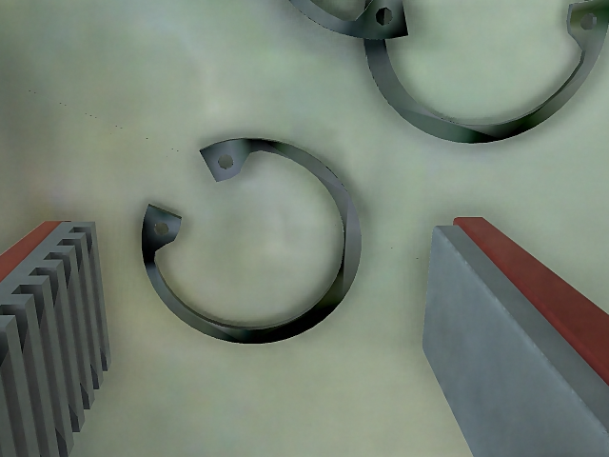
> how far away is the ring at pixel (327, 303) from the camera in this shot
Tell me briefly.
About 9.7 cm from the camera.
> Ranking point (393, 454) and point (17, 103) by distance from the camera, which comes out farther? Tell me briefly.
My answer is point (393, 454).
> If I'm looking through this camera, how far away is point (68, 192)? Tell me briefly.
9.0 cm or so.
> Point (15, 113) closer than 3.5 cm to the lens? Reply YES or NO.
NO
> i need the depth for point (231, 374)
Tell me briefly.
10.3 cm.
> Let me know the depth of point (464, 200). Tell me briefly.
9.4 cm or so.
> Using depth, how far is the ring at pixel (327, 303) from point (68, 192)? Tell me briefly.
Roughly 4.5 cm.
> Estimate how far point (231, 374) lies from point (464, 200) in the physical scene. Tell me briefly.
About 5.0 cm, straight-line.
